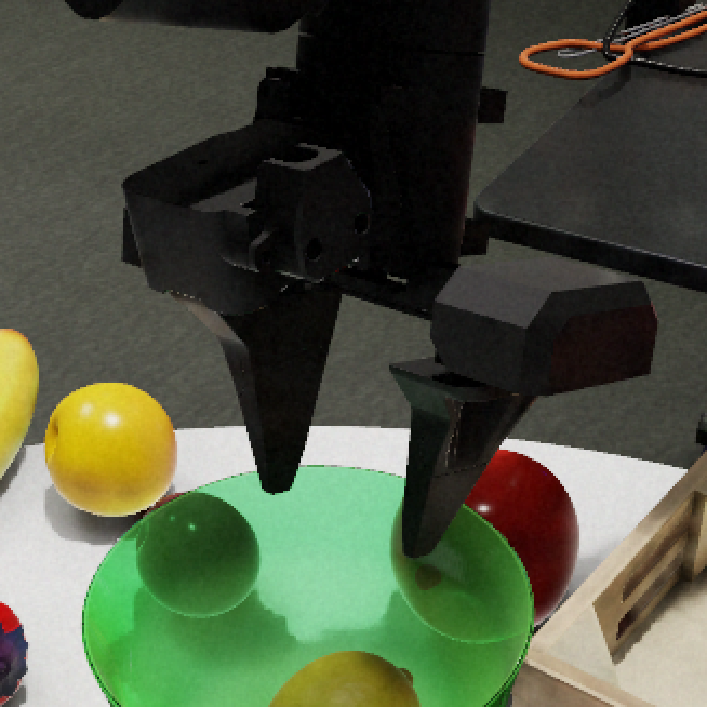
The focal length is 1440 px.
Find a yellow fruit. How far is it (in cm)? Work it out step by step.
Location: (117, 437)
Opposite edges: (43, 449), (177, 449)
Size in pixels = 177 − 43 = 134 px
Actual size ≈ 6.0 cm
Depth = focal length × actual size / size in pixels = 1440 × 6.0 / 134 = 64.5 cm
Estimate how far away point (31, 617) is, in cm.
60.2
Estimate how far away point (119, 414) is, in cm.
62.8
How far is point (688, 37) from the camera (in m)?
1.05
